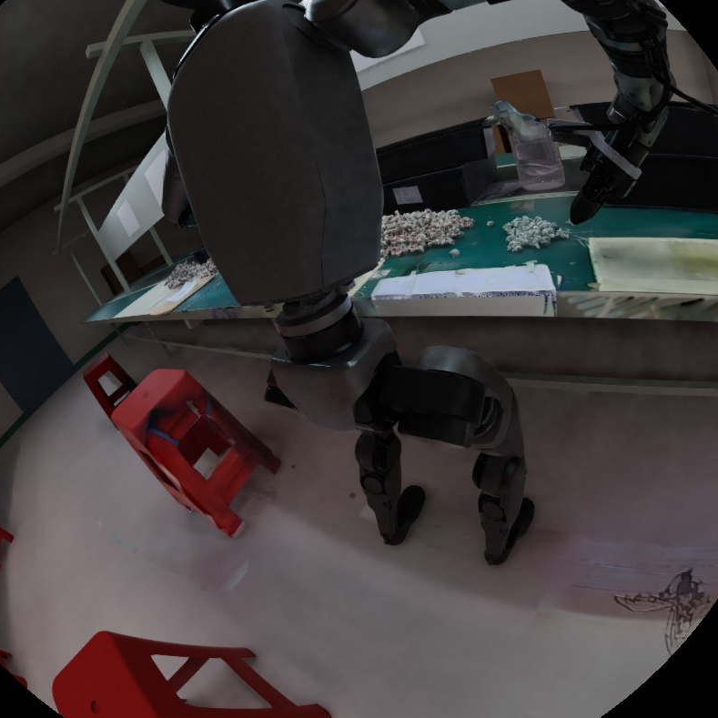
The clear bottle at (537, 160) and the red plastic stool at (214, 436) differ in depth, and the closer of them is the clear bottle.
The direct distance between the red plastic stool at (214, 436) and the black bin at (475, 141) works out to 147.9 cm.
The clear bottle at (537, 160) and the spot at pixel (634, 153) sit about 43.0 cm from each other.
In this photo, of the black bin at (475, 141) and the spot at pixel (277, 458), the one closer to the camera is the black bin at (475, 141).
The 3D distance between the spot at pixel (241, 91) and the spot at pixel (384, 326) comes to 26.9 cm.
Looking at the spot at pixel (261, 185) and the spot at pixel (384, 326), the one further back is the spot at pixel (384, 326).
